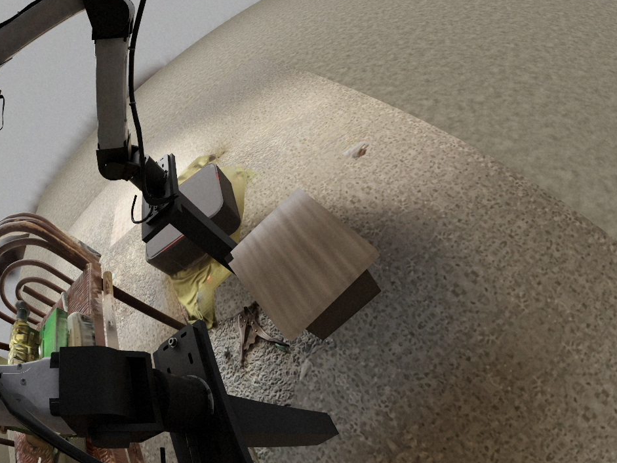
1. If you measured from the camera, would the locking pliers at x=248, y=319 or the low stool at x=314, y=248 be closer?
low stool
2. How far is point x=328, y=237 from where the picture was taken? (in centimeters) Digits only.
62.2
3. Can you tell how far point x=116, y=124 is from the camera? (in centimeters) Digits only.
49.1
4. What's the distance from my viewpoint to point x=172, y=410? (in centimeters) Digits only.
25.8
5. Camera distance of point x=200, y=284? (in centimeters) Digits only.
95.2
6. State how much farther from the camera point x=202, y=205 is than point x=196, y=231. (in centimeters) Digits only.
28.3
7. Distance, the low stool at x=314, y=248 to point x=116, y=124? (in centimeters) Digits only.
43.4
